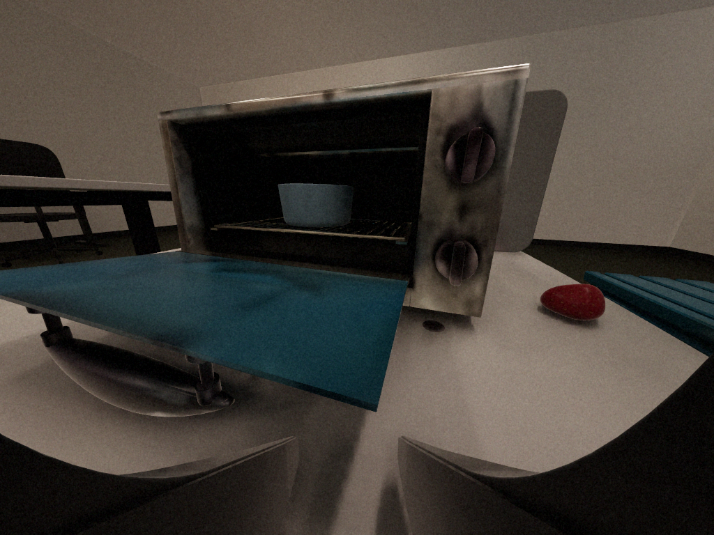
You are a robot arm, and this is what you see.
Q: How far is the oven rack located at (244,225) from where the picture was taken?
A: The camera is 31.2 cm from the oven rack located at (244,225).
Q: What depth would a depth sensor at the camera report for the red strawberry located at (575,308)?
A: Maybe 21.0 cm.
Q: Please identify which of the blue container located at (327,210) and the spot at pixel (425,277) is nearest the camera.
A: Looks like the spot at pixel (425,277).
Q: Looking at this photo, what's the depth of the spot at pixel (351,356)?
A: Somewhere near 8.0 cm.
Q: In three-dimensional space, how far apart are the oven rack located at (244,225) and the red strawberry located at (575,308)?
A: Straight line: 40.7 cm.
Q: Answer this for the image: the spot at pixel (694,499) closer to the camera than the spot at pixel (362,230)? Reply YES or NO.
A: YES
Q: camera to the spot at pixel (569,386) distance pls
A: Maybe 14.1 cm.
